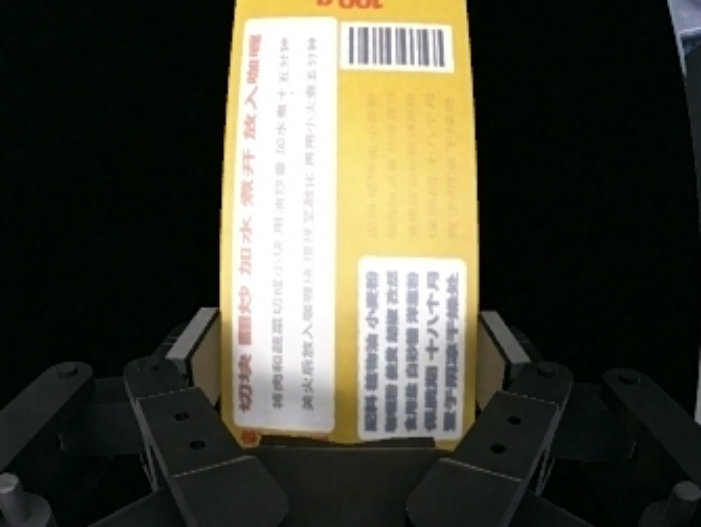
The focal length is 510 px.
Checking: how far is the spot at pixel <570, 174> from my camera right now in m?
0.191 m.
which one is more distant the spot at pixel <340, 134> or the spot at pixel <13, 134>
The spot at pixel <13, 134>.
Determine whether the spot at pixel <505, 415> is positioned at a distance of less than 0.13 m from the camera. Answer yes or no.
Yes.
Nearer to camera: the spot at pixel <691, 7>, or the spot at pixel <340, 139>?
The spot at pixel <340, 139>.
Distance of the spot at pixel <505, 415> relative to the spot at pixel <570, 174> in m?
0.140 m.
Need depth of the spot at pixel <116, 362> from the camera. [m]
0.185 m.
